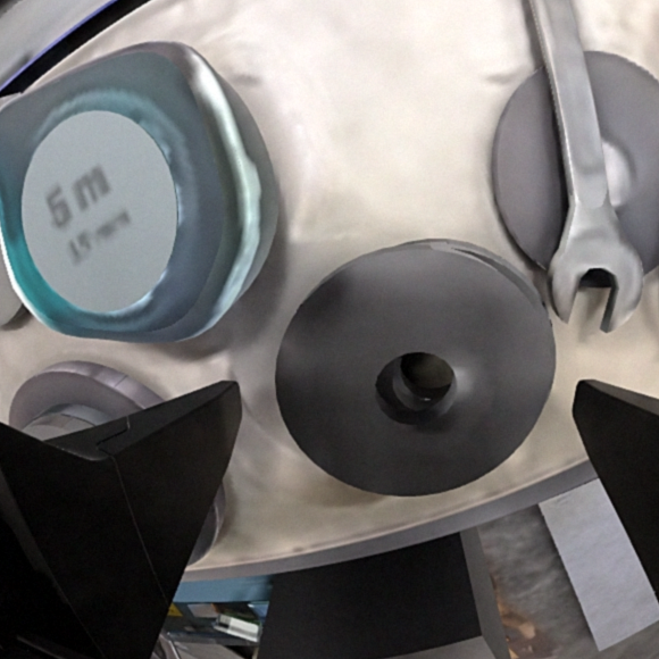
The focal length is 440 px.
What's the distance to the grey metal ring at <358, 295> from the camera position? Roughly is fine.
11 cm
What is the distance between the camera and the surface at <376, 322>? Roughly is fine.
11 cm
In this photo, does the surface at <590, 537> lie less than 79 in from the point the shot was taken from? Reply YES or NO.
YES
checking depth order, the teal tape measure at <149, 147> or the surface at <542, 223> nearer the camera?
the teal tape measure at <149, 147>
